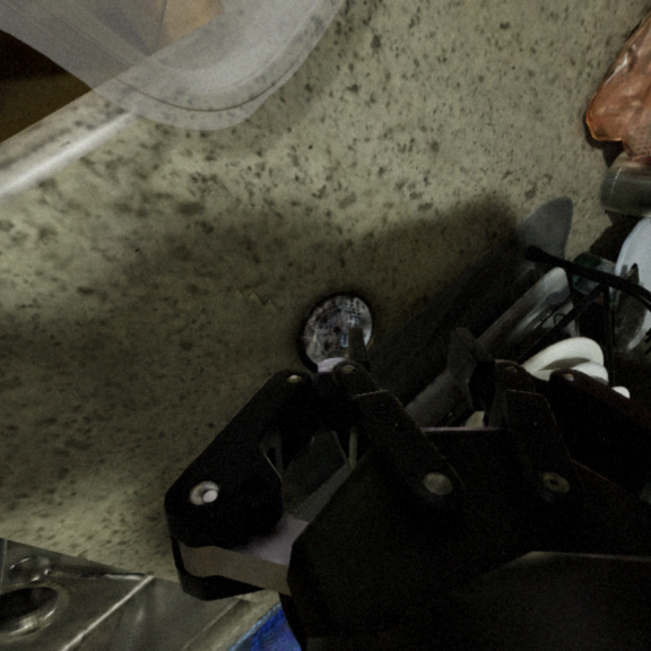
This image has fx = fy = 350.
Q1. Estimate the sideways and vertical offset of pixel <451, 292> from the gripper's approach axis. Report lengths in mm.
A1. 80 mm to the right / 32 mm down

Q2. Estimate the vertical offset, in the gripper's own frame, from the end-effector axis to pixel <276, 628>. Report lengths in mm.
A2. 320 mm down

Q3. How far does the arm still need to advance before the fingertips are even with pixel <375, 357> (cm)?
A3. 15.1 cm

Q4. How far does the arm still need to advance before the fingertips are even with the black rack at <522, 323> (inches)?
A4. 7.2 in

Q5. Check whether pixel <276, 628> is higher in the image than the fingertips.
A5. No

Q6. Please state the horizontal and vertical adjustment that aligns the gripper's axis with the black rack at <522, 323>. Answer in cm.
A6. 16.2 cm to the right / 7.0 cm down

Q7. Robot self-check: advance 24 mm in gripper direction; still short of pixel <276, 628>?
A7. Yes

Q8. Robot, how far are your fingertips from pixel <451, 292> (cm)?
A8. 20.0 cm

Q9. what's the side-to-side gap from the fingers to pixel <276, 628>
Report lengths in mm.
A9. 100 mm to the left

